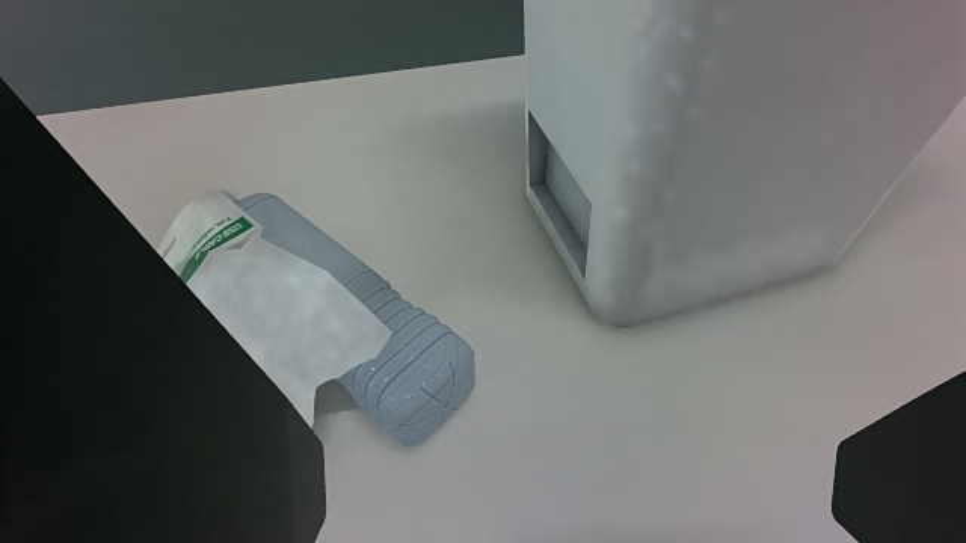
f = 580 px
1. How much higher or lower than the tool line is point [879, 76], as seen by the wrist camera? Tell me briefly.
Around 3.6 inches up, I think.
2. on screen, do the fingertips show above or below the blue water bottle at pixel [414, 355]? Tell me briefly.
In the photo, the fingertips are below the blue water bottle at pixel [414, 355].
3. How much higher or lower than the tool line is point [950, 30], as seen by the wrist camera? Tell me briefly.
Around 4.4 inches up, I think.
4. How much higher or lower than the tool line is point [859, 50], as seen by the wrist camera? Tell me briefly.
Around 4.0 inches up, I think.
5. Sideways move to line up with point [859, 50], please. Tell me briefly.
About 6.0 inches to the right, I think.
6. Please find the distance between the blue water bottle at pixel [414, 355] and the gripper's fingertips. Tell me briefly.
9.3 inches from the fingertips.
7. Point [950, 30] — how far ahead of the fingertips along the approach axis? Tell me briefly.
7.9 inches from the fingertips.
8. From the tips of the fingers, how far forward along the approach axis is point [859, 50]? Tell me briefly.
About 7.4 inches, forward only.
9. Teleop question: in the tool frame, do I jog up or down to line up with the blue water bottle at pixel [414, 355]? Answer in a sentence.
Move down.
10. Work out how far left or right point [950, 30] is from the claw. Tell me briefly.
Roughly 7.9 inches to the right.
